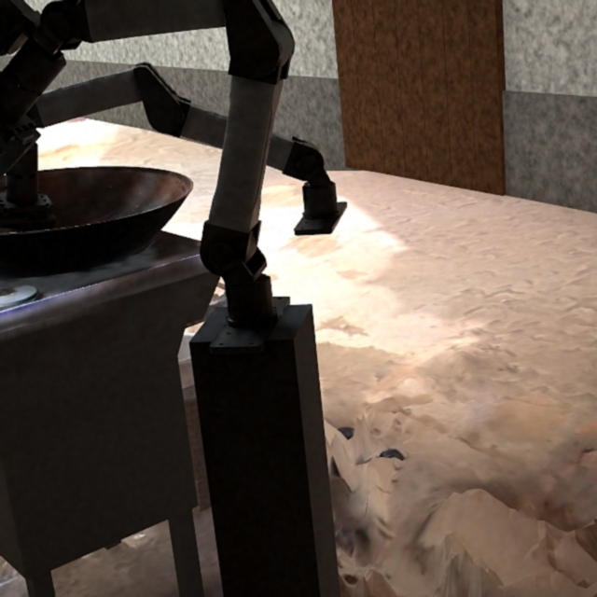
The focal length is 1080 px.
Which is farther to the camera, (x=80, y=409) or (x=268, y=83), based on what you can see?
(x=80, y=409)

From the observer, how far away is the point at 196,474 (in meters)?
2.38

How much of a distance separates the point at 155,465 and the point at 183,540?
0.600ft

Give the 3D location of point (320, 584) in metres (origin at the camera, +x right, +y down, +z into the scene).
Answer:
(0.031, 0.398, 1.499)

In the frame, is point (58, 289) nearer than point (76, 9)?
No

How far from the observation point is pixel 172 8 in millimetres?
1320

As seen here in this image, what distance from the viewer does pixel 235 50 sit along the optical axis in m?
1.30

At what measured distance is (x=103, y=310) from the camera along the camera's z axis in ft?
5.64

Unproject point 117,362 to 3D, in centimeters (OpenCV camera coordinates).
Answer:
(-30.9, 10.9, 183.4)

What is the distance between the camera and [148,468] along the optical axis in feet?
6.35

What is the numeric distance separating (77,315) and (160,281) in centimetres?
15.2

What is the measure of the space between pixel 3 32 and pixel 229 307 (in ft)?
1.50

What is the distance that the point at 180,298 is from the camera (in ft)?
5.94

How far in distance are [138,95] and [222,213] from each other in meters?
0.57

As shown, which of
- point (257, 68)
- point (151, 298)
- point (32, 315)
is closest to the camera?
point (257, 68)

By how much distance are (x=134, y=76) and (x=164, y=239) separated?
0.30 m

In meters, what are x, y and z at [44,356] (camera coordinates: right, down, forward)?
(-0.397, 0.091, 1.683)

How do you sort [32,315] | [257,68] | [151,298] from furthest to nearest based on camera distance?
[151,298]
[32,315]
[257,68]

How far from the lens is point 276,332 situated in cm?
141.1

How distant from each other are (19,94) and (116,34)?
0.16 metres

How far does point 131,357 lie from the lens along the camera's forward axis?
185.1cm

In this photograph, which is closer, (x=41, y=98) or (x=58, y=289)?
(x=58, y=289)

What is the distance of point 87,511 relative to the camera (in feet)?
6.15
